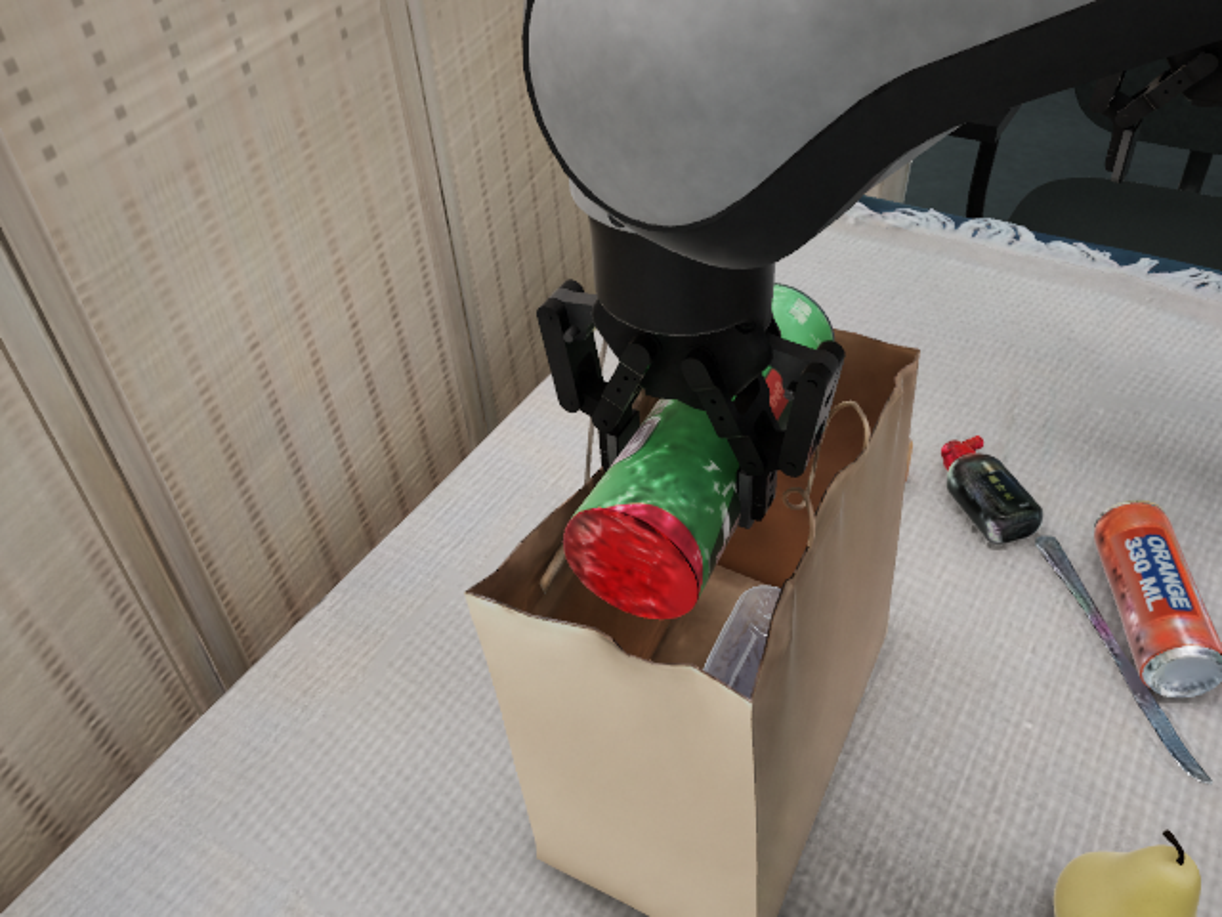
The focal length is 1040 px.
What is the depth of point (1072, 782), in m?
0.694
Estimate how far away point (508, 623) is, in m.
0.492
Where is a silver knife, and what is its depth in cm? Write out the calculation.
Pixel: (1051, 556)
Opposite edges: (1040, 535), (1201, 783)
Span in pixels = sqrt((1201 - 1040)^2 + (783 - 535)^2) = 296 px
True span ≈ 22.4 cm
Depth = focal length * true span / span in pixels = 1040 * 22.4 / 296 = 78.7 cm
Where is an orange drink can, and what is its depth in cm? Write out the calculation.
Pixel: (1161, 606)
Opposite edges: (1127, 500), (1192, 696)
Span in pixels = sqrt((1192 - 1127)^2 + (696 - 500)^2) = 206 px
True span ≈ 15.4 cm
Depth = focal length * true span / span in pixels = 1040 * 15.4 / 206 = 77.7 cm
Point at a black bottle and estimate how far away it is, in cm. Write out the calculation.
Pixel: (993, 497)
Opposite edges: (956, 459), (1027, 538)
Span in pixels = sqrt((1027 - 956)^2 + (538 - 459)^2) = 106 px
True span ≈ 8.7 cm
Depth = focal length * true span / span in pixels = 1040 * 8.7 / 106 = 85.4 cm
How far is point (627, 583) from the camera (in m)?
0.475
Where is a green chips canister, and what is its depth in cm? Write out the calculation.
Pixel: (636, 511)
Opposite edges: (607, 470), (721, 555)
Span in pixels = sqrt((721 - 607)^2 + (555 - 470)^2) = 142 px
True span ≈ 6.5 cm
Depth = focal length * true span / span in pixels = 1040 * 6.5 / 142 = 47.6 cm
